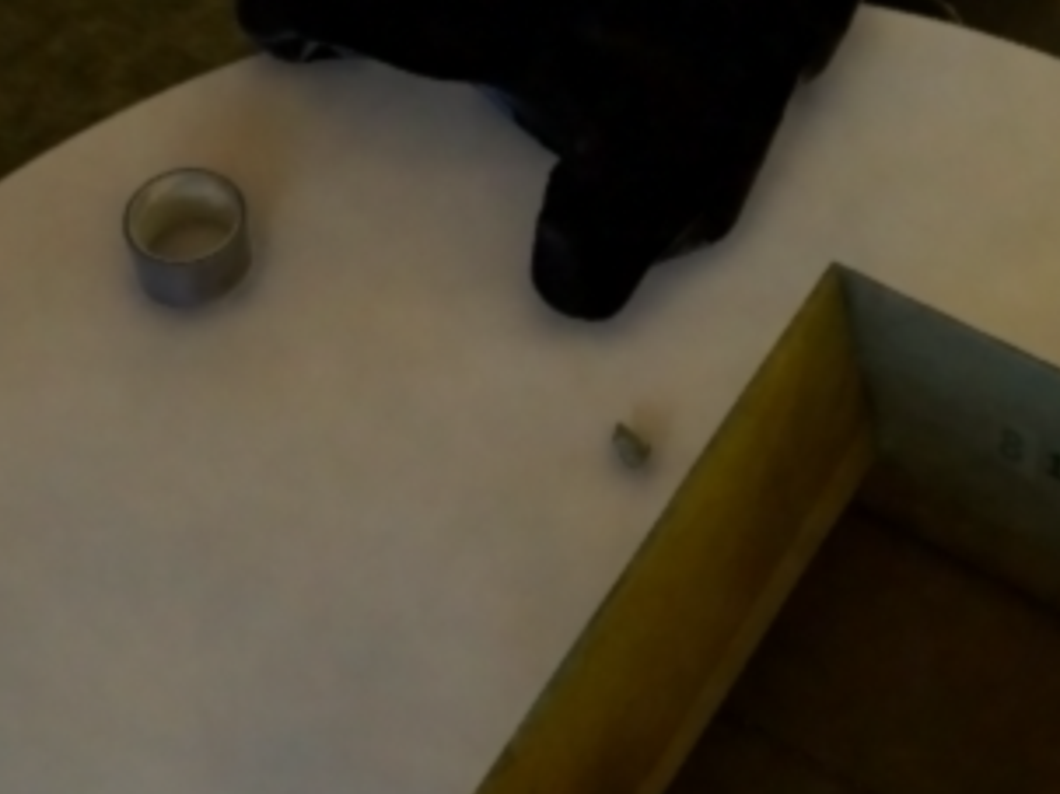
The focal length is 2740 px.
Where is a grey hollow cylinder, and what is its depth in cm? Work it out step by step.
Location: (194, 278)
Opposite edges: (173, 171), (207, 307)
Size in the image = √((207 - 173)² + (307 - 171)²) = 140 px
True size ≈ 10.2 cm
Distance from the camera = focal length · true size / size in the image = 2740 · 10.2 / 140 = 199.6 cm
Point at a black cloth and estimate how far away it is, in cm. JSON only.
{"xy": [694, 78], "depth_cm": 197.2}
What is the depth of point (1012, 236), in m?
1.997
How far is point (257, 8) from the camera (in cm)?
206.9
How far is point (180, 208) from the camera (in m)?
2.018
